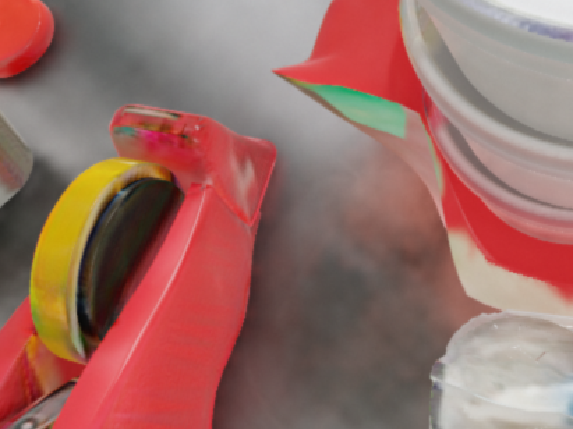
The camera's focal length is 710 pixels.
distance from camera to the red bottle cap seen at (28, 29)? about 489 millimeters
Is it the red tape dispenser seen at (177, 204) or pixel (230, 88) that's farther from the camera? pixel (230, 88)
need distance the red tape dispenser seen at (177, 204) to the red bottle cap seen at (28, 29) about 217 millimeters
Which one's nearer, pixel (158, 80) or pixel (216, 258)? pixel (216, 258)
How far back from the lens is pixel (179, 417)? about 344 millimeters
In this image, which is closer: pixel (42, 7) or pixel (338, 399)? pixel (338, 399)
i need the depth for pixel (342, 372) about 365 millimeters
